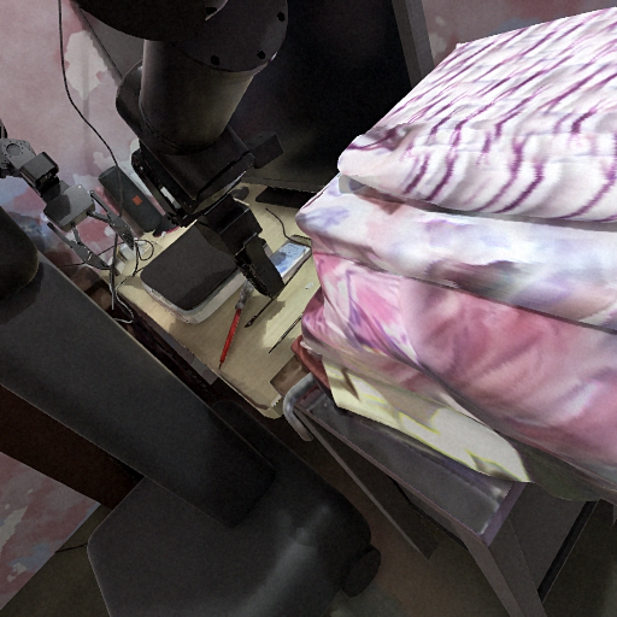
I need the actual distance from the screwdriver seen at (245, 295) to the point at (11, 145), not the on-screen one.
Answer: 18.6 inches
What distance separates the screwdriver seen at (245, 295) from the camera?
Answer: 28.1 inches
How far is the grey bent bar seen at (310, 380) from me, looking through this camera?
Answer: 18.3 inches
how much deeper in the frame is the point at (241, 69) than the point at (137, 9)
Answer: 2.6 inches
